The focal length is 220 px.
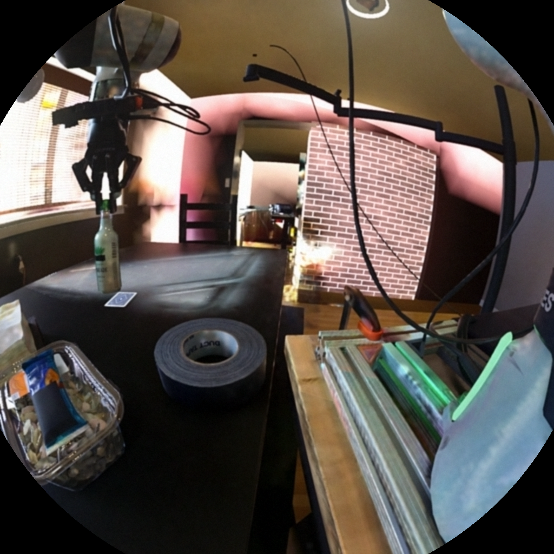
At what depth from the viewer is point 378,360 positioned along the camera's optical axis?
0.243 metres

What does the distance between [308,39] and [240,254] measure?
182.5cm

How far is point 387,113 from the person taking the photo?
0.382 m

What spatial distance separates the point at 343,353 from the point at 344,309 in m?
0.101

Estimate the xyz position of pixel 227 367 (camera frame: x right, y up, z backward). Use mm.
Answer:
(-59, -107, -238)

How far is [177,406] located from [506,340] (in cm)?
32.5

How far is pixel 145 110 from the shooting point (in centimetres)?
24.5

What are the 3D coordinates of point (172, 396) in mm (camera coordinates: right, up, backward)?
(-130, -149, -221)

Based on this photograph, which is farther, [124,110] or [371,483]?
[124,110]

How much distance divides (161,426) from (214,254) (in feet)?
2.895

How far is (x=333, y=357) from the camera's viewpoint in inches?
8.51

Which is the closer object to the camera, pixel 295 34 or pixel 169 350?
pixel 169 350

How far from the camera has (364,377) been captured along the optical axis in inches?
7.26

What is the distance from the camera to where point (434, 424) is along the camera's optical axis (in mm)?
127

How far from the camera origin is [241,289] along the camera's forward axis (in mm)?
606

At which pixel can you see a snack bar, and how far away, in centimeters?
[59, 387], 11.0 centimeters

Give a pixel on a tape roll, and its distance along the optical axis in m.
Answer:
(188, 377), 0.212 m

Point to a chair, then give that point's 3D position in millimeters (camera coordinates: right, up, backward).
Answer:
[233,240], at (-291, 247, -1437)

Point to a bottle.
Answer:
(111, 250)

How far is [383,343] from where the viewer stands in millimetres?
242

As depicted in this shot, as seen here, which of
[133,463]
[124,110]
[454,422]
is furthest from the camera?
[124,110]

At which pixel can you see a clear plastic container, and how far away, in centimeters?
(104, 440), 10.6 centimeters
